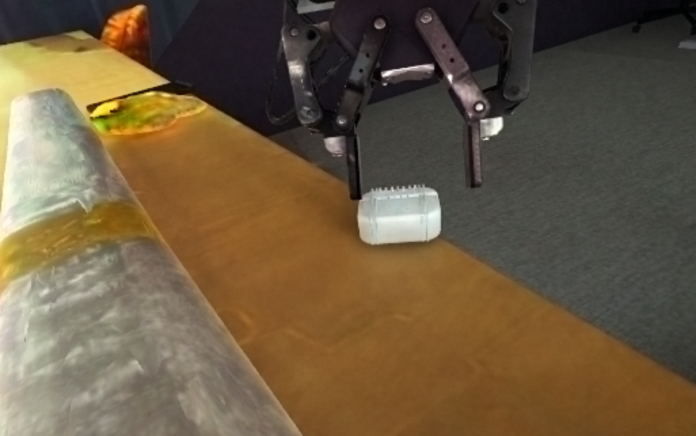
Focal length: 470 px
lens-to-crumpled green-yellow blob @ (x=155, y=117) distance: 54.8 cm
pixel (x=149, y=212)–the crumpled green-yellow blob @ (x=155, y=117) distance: 22.9 cm
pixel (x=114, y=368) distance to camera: 11.1 cm
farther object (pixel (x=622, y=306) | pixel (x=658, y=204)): pixel (x=658, y=204)
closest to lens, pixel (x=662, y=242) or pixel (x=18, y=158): pixel (x=18, y=158)
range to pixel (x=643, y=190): 168.6 cm
